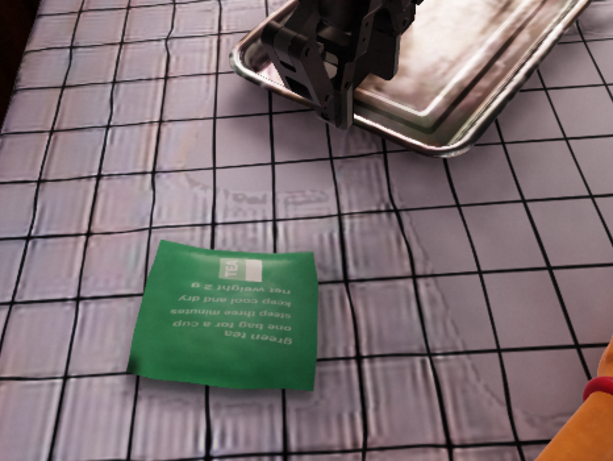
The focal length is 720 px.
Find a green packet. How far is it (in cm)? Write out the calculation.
Position in the image: (221, 320)
Opposite edges: (139, 309), (316, 323)
Span in the image = √((316 − 139)² + (323 − 309)²) = 178 px
Physical span ≈ 9.9 cm
Depth = focal length × physical span ÷ span in the image = 720 × 9.9 ÷ 178 = 40.0 cm
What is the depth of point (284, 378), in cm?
36.8
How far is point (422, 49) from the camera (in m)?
0.528
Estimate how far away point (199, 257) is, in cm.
42.3
